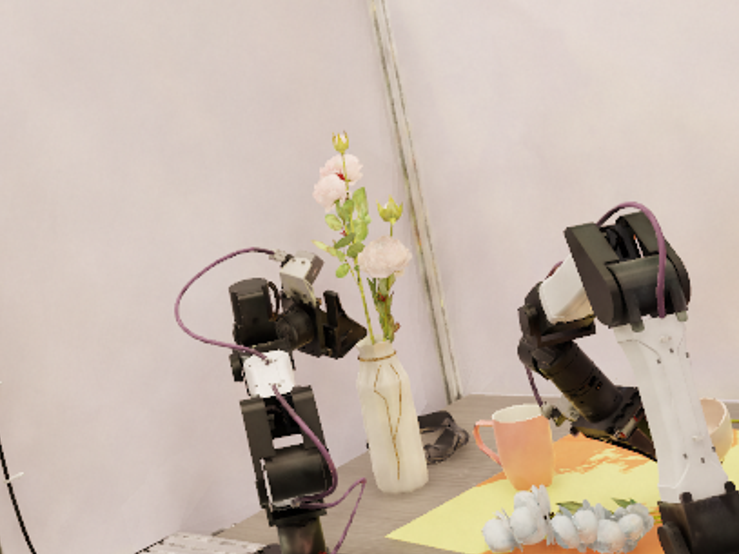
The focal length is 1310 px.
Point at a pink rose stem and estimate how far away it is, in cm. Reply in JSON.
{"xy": [344, 171], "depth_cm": 212.9}
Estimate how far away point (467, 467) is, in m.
2.089
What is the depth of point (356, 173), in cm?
215.7
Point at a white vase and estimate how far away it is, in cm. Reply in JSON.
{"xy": [389, 449], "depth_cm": 202.3}
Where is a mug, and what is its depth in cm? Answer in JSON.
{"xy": [518, 422], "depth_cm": 189.7}
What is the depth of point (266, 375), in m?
1.666
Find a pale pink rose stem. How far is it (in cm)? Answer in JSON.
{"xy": [384, 264], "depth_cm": 190.7}
